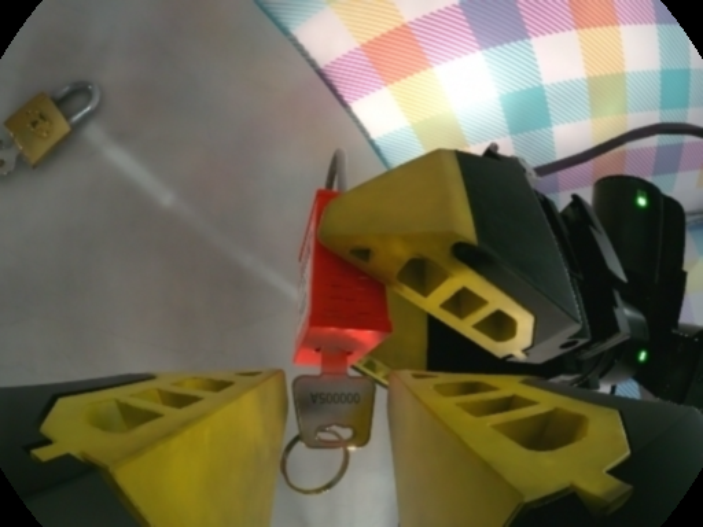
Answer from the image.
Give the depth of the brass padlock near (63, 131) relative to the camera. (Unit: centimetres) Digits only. 10
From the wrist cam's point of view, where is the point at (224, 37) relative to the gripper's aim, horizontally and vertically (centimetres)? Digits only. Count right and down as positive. (-15, -27)
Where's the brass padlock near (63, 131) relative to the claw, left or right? left
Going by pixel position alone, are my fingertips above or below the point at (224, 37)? Below.
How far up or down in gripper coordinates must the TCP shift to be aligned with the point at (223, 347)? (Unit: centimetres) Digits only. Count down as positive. 6
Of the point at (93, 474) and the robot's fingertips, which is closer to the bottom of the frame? The point at (93, 474).
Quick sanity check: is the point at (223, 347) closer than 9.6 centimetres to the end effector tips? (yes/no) No.
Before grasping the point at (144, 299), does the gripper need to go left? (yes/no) Yes.
